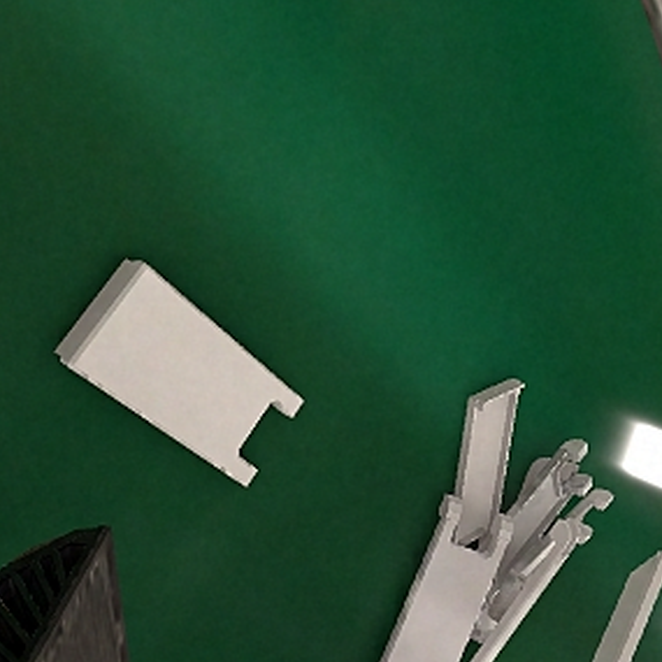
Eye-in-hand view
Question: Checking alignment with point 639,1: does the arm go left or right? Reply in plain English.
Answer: Measured against the claw, point 639,1 lies right.

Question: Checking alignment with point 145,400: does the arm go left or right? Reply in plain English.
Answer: Measured against the claw, point 145,400 lies left.

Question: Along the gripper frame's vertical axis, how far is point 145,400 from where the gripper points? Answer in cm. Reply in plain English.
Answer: The TCP, moving up or down in the tool frame to center on point 145,400, needs to go 5.6 centimeters down.

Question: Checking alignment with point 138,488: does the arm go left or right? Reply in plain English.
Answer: Measured against the claw, point 138,488 lies left.

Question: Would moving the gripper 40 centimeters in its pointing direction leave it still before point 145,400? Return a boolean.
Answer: False

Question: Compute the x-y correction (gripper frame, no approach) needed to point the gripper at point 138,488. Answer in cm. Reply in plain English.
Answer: In the tool frame, pointing the fingers straight at point 138,488 calls for a shift of 10.6 centimeters to the left and 9.6 centimeters down.

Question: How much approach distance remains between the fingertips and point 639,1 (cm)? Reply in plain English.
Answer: The gripper's remaining advance to be level with point 639,1 is 40.9 centimeters.

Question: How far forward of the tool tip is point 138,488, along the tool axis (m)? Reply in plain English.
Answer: Only counting the approach direction, point 138,488 is forward of the fingertip plane by 0.178 meters.

